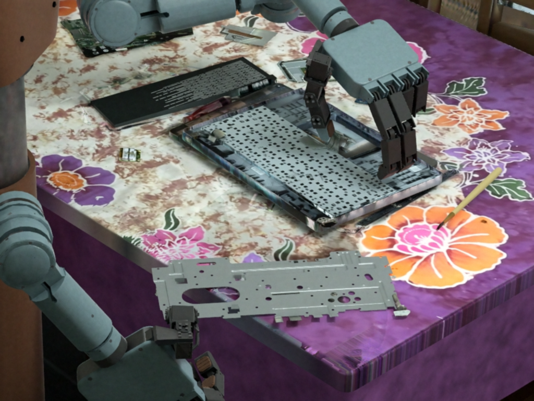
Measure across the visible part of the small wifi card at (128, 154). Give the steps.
Real size ≈ 2.9 cm
Endpoints: (119, 154), (140, 155)
Size in pixels = √((140 - 119)² + (155 - 154)²) = 21 px
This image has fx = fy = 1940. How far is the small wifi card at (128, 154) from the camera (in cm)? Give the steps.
Depth = focal length · real size / size in pixels = 1940 · 2.9 / 21 = 267.9 cm
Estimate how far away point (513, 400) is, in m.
2.754
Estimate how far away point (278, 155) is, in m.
2.642
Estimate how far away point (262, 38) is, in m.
2.986
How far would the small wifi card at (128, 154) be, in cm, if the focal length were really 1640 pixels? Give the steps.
Depth = focal length · real size / size in pixels = 1640 · 2.9 / 21 = 226.5 cm
